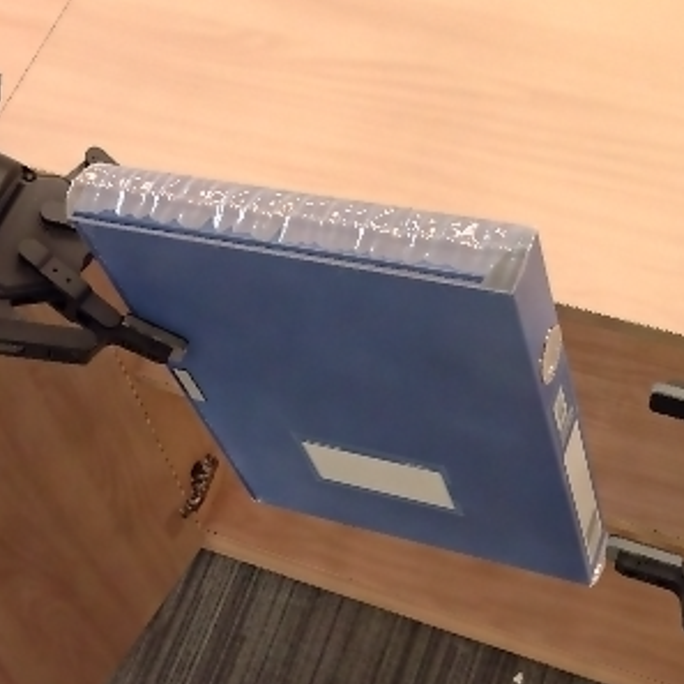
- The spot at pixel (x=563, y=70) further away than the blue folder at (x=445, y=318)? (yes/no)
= Yes
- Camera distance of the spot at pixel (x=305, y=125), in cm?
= 108.6
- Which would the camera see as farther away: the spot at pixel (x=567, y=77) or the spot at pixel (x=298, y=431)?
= spot at pixel (x=567, y=77)
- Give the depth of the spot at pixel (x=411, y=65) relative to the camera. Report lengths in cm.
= 110.5
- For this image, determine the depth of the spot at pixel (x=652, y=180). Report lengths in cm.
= 102.6
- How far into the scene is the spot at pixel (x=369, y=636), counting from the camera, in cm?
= 179.7
